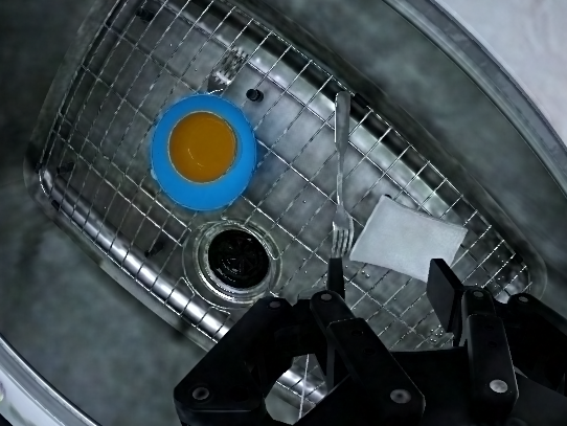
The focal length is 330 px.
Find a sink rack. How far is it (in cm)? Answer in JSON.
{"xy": [143, 16], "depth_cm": 28.2}
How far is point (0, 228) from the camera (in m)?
0.273
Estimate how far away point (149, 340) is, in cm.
35.9
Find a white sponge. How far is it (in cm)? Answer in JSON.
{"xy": [415, 237], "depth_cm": 34.0}
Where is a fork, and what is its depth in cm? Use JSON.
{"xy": [341, 99], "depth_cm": 30.6}
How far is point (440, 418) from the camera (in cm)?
6.8
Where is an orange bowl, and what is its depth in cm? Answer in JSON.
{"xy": [207, 150], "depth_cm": 33.0}
